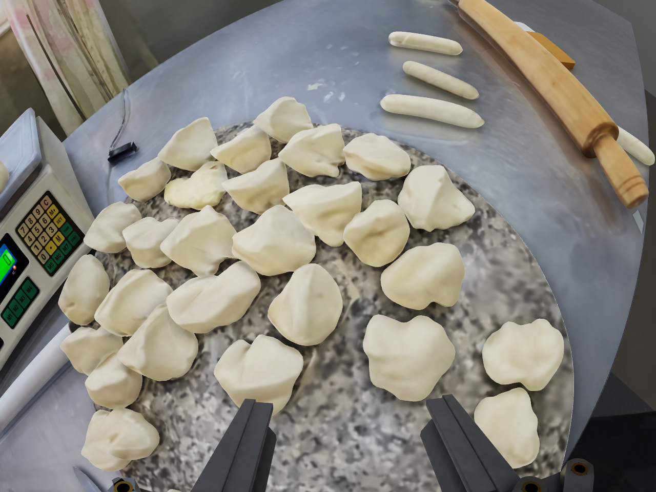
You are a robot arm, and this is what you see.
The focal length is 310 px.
need to line the fingers up with the cream dough roll near [420, 72], which way, left or right? right
wrist camera: gripper needs up or down to point at the cream dough roll near [420, 72]? up
What's the offset between my fingertips and pixel [481, 192], per axis of my own frame? right: 5.4 inches; up: 4.3 inches; forward: 6.4 inches
so is pixel [251, 290] left of the tool tip or what
(yes/no) yes
Relative to the gripper, is pixel [168, 156] on the left? (yes/no) yes
If the end effector travels 6 inches straight along where it's pointed, does it stop short of the cream dough roll near [420, 72]? (yes/no) yes
Along the gripper's pointing direction, how far is the fingertip plane from pixel [168, 156]? 6.2 inches
